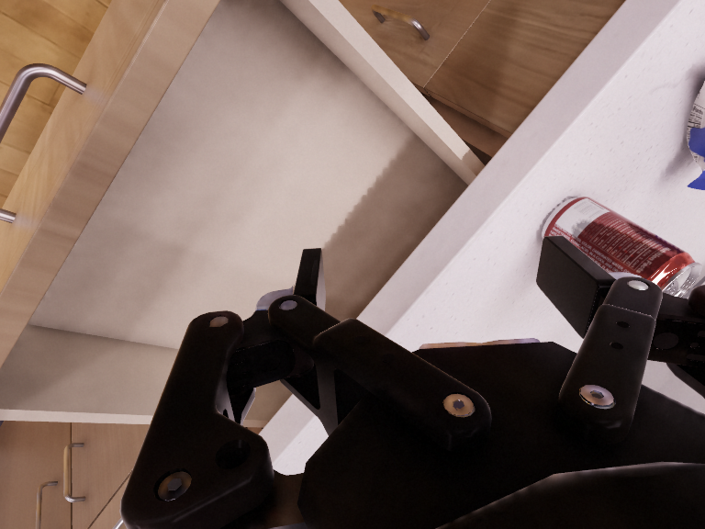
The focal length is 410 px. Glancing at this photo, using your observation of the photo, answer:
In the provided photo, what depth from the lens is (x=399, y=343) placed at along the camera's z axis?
0.37 metres

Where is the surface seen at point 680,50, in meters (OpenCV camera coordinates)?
(0.247, -0.161, 0.310)

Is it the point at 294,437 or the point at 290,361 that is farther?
the point at 294,437

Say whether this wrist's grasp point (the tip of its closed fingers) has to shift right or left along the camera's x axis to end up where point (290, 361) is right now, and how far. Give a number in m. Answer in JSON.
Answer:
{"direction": "left", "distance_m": 0.048}

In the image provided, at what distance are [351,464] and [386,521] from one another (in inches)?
0.46

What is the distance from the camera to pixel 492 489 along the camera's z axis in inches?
2.64

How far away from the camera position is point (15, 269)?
224 mm

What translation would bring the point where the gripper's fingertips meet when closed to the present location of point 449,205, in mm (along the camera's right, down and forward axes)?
(97, -72, 373)

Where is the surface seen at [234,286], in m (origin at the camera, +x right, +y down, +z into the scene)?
(-0.130, 0.024, 0.458)

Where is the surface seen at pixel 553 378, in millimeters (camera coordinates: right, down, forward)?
(43, 24, 88)

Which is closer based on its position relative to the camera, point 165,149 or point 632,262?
point 632,262

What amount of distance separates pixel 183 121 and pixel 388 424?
325 mm

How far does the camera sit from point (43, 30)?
78.2 centimetres

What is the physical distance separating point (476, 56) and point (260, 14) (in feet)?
0.75

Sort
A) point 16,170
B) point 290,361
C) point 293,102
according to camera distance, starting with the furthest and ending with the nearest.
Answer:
point 16,170, point 293,102, point 290,361

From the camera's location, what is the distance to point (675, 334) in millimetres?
113

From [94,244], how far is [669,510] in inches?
16.16

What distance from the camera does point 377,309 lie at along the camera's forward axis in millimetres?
370

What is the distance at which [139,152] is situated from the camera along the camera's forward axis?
333mm

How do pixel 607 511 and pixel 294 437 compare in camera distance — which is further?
pixel 294 437

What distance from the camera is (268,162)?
38.9 cm

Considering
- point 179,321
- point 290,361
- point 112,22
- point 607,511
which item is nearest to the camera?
point 607,511

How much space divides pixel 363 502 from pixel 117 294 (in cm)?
40.1

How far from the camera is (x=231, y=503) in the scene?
6.8cm

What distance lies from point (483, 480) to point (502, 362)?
3.1cm

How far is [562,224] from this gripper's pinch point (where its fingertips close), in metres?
0.23

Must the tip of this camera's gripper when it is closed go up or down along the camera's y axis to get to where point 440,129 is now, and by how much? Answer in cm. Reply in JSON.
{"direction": "up", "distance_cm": 10.5}
